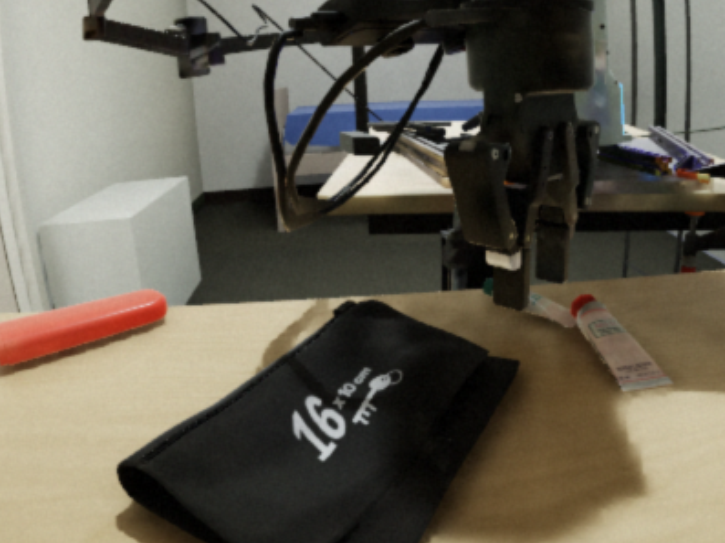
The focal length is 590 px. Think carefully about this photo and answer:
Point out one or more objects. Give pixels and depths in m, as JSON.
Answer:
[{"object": "red capped pink tube", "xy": [643, 370], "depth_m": 0.268}, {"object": "black pouch", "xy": [375, 447], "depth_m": 0.221}]

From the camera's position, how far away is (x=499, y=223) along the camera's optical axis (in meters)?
0.29

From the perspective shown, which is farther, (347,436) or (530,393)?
(530,393)

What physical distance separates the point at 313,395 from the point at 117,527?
3.82 inches

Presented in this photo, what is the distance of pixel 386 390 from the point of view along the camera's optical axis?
245 mm

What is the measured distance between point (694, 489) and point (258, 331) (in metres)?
0.25

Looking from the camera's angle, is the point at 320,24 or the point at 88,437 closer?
the point at 88,437

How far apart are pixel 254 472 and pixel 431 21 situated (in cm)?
20.2

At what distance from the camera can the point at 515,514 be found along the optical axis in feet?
0.62

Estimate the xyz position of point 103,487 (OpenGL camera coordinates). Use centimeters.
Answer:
(-10.4, -8.7, -21.0)

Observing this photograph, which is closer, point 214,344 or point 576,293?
point 214,344

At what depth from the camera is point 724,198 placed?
0.66 meters

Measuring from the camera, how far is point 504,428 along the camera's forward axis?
24.2 centimetres

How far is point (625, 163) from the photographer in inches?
29.65

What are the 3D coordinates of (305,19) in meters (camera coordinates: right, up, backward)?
(-0.030, 0.133, -0.290)

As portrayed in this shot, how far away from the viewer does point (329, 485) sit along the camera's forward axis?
0.20 m

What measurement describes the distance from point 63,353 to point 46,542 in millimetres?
172

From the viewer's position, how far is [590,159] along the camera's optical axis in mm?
355
